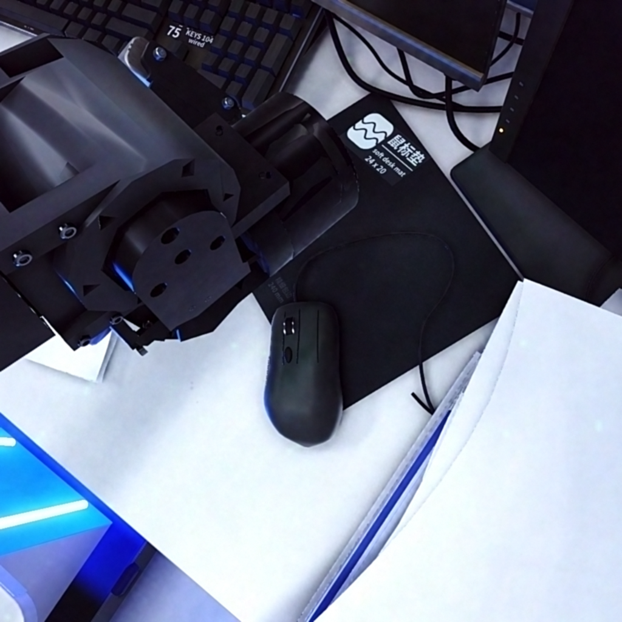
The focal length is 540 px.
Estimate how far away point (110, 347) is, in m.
0.511
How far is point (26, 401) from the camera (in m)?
0.517
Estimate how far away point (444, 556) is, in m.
0.323
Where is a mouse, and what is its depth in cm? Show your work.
Position in the image: (297, 361)
Endpoints: (302, 302), (302, 446)
Size in the image = 446 - 302 = 144 px
True size ≈ 12.2 cm
Depth = focal length * true size / size in the image = 540 * 12.2 / 144 = 45.8 cm
